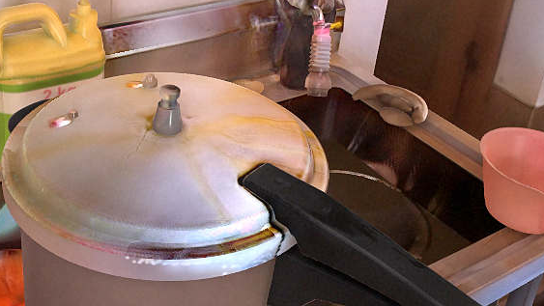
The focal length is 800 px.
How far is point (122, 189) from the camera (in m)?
0.684
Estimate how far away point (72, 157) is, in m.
0.716
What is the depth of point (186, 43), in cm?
124.4
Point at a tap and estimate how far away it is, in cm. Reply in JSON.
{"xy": [311, 5], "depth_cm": 117.8}
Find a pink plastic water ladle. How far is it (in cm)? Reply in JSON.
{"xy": [543, 182], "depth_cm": 113.6}
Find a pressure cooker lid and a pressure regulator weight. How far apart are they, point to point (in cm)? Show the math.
Pressure cooker lid: at (243, 208), depth ≈ 68.9 cm
Pressure regulator weight: at (169, 94), depth ≈ 73.6 cm
Difference across the image ≈ 12.0 cm
Depth difference = 73.6 - 68.9 = 4.7 cm
Straight-line distance = sqrt(difference across the image^2 + depth difference^2) = sqrt(12.0^2 + 4.7^2) = 12.9 cm
